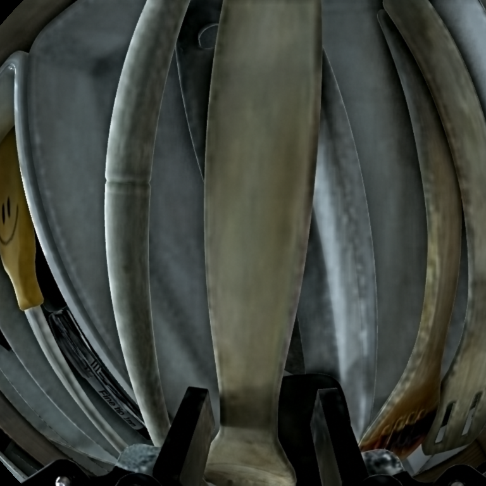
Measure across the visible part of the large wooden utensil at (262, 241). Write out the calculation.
Physical size ≈ 2.2 cm
Endpoints: (204, 238), (307, 245)
Apparent size = sqrt((307 - 204)^2 + (245 - 238)^2) = 103 px
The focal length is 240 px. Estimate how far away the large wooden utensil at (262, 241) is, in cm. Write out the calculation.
Distance = focal length * physical size / apparent size = 240 * 2.2 / 103 = 5.1 cm
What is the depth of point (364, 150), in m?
0.091
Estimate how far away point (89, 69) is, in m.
0.067
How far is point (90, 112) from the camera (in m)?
0.072
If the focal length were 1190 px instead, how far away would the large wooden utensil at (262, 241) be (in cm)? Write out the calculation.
Distance = focal length * physical size / apparent size = 1190 * 2.2 / 103 = 25.4 cm
